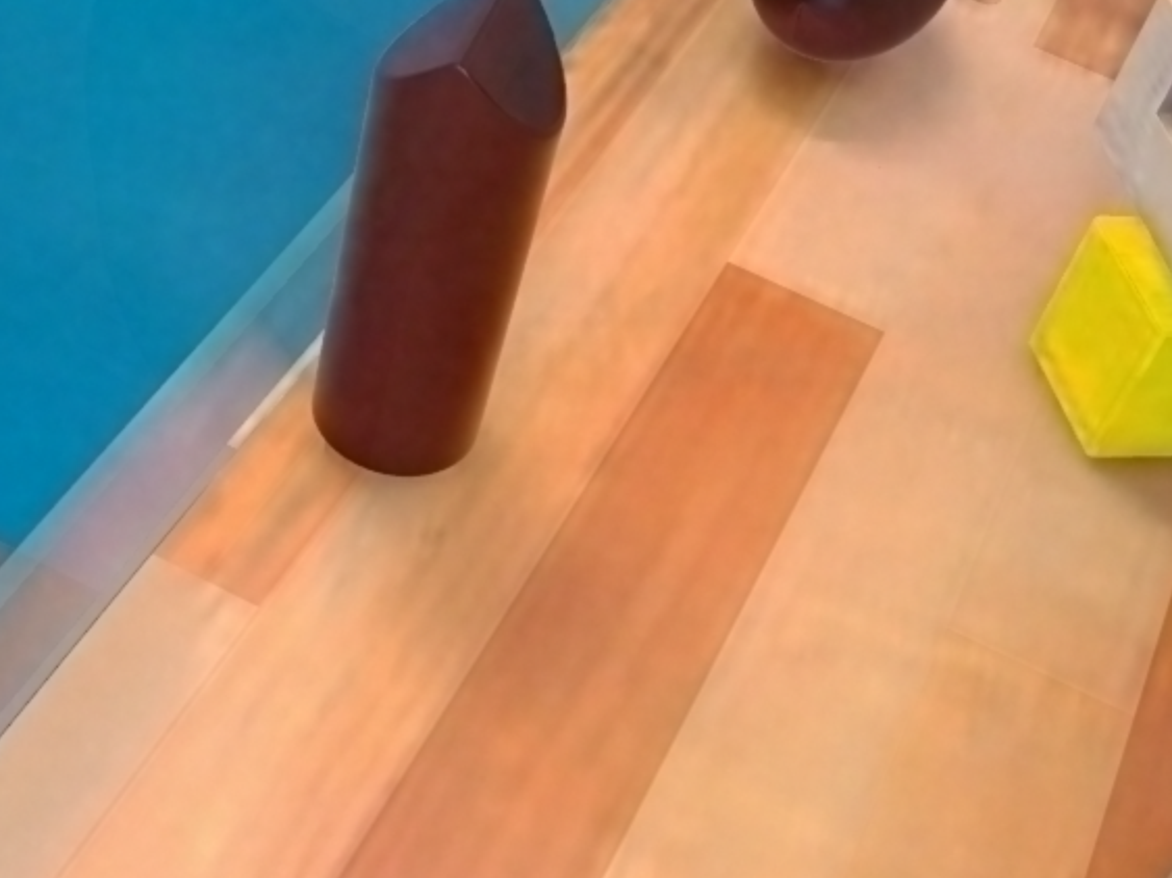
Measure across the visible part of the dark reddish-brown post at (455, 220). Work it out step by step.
Actual size ≈ 2.6 cm
Opposite edges: (349, 200), (532, 235)
Size in the image = sqrt((532 - 349)^2 + (235 - 200)^2) = 186 px
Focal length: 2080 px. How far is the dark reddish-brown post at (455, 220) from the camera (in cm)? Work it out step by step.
Distance = focal length * actual size / size in the image = 2080 * 2.6 / 186 = 29.1 cm
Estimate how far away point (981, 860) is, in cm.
29.2
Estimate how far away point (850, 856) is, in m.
0.288
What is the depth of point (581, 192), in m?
0.375
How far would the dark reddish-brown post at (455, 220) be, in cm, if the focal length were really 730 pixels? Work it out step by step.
Distance = focal length * actual size / size in the image = 730 * 2.6 / 186 = 10.2 cm
